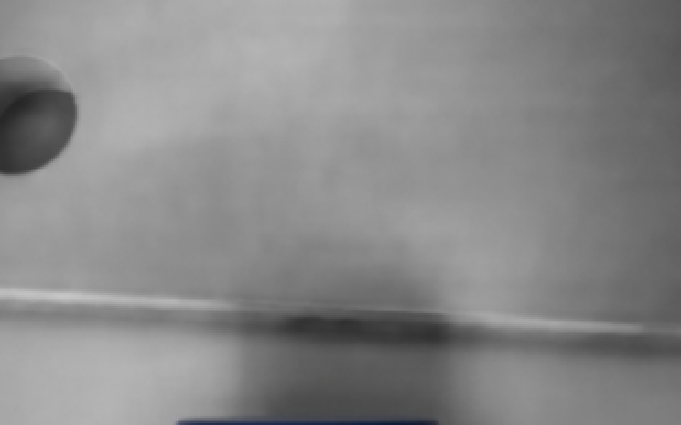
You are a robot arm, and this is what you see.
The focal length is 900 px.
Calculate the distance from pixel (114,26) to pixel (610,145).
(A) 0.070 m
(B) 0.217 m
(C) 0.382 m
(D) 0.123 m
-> A
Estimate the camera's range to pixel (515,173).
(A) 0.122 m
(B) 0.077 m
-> A
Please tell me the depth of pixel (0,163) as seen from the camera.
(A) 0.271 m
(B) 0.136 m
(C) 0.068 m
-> B
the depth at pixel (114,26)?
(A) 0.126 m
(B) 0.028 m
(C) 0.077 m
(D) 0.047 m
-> A
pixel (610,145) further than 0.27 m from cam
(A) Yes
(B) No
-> B
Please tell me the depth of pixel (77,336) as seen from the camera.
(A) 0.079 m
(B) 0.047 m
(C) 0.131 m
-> C
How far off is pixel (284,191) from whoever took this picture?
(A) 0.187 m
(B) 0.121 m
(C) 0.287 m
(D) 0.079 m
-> B
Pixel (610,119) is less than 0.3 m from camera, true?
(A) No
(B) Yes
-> B
